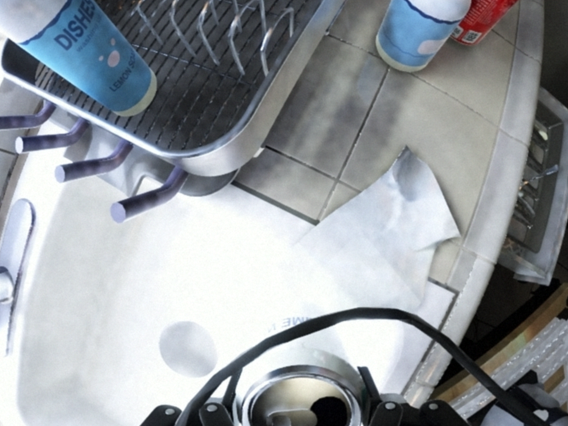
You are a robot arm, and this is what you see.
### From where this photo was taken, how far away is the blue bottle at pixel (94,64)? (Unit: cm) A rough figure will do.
16

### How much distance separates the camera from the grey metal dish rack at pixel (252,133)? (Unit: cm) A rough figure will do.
20

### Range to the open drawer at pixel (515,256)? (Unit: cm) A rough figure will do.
43

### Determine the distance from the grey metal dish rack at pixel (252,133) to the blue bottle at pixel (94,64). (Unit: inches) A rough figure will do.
5

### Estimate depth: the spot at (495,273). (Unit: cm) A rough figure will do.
117

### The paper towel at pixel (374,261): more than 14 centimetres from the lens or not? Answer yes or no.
Yes

